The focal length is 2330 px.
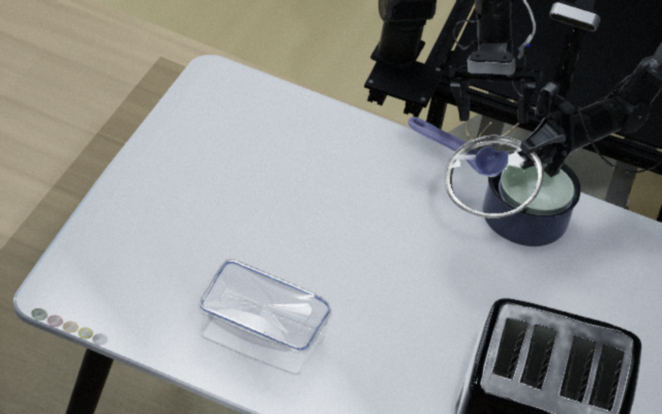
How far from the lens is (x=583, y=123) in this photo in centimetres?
394.0

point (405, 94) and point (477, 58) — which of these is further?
point (405, 94)

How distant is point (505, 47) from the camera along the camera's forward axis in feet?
12.617

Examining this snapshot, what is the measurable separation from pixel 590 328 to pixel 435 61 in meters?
0.907

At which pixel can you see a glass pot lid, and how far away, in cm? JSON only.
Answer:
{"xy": [503, 173], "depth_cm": 393.2}

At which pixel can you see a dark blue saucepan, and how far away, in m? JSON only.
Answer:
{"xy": [534, 231], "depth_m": 4.043}

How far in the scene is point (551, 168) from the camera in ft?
13.279

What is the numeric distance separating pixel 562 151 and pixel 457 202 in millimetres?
211

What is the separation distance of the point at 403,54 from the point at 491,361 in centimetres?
90.1

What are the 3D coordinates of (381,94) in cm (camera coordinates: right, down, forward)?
(9.4, -21.0, 437.1)

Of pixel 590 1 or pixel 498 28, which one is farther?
pixel 590 1

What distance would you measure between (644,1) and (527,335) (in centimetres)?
124.6

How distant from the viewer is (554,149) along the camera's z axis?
3.996 metres

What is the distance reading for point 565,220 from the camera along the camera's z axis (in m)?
4.062

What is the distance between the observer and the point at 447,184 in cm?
395.4

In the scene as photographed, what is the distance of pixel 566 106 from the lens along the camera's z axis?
155.42 inches

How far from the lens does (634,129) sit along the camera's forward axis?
4068 millimetres

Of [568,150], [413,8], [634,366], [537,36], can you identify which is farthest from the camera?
[537,36]

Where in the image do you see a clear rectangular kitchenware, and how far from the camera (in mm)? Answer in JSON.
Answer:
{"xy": [304, 319], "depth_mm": 3781}

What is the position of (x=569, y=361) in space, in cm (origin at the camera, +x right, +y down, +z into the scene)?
(38.3, 24.8, 374.8)
